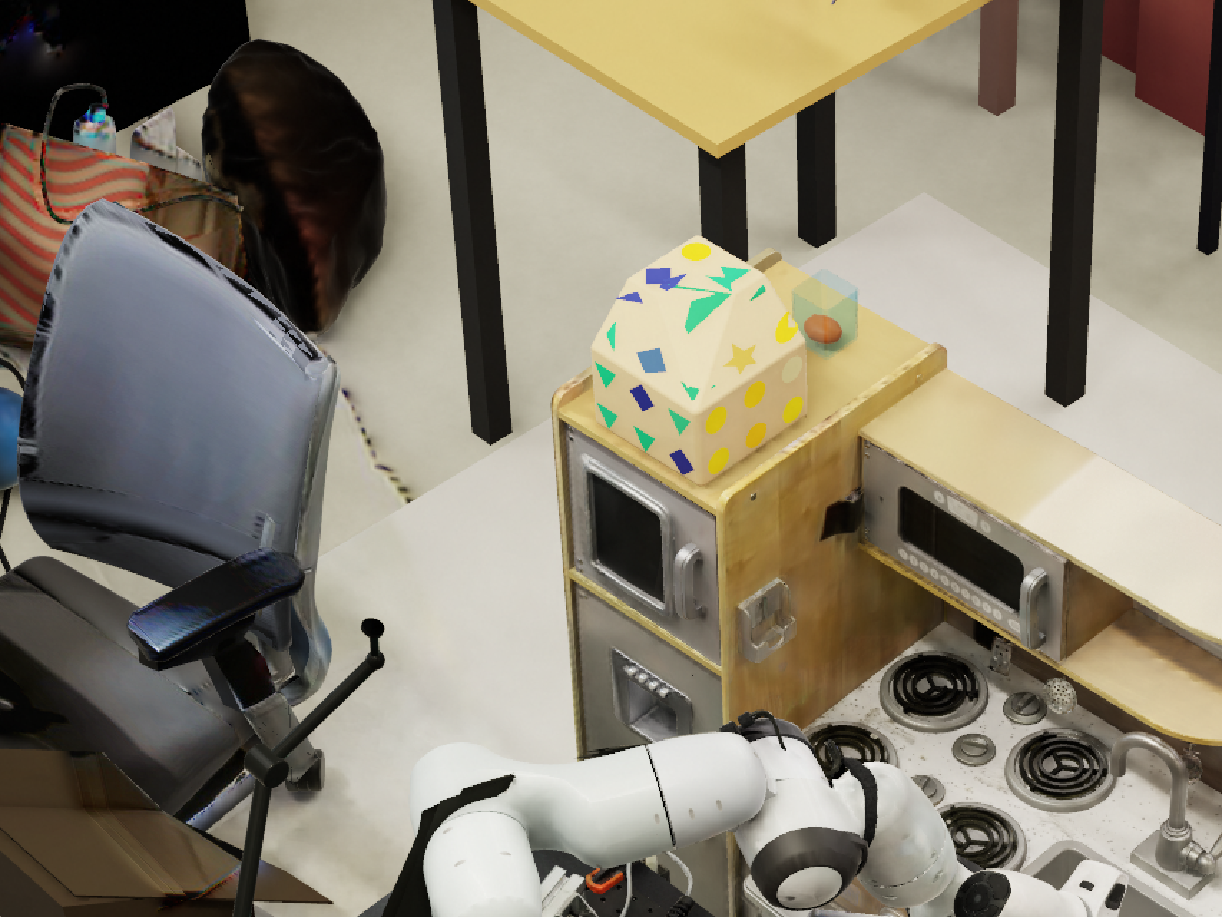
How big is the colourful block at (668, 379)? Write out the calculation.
True size ≈ 26.0 cm
Edges: (601, 426), (781, 302)
Apparent size = √((781 − 601)² + (426 − 302)²) = 219 px
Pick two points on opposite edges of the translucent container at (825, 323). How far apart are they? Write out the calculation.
True size ≈ 10.8 cm
Edges: (825, 269), (825, 359)
Apparent size = 359 − 269 = 90 px
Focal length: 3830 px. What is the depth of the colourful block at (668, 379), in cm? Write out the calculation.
Distance from the camera = focal length × true size / apparent size = 3830 × 26.0 / 219 = 454.7 cm
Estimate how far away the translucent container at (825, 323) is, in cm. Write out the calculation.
Distance from the camera = focal length × true size / apparent size = 3830 × 10.8 / 90 = 459.6 cm
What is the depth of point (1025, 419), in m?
4.488
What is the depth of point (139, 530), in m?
4.889
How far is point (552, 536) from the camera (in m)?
5.821
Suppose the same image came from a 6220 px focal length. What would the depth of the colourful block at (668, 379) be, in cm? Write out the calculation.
Distance from the camera = focal length × true size / apparent size = 6220 × 26.0 / 219 = 738.4 cm
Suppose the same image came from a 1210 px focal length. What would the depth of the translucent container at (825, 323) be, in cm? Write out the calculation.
Distance from the camera = focal length × true size / apparent size = 1210 × 10.8 / 90 = 145.2 cm
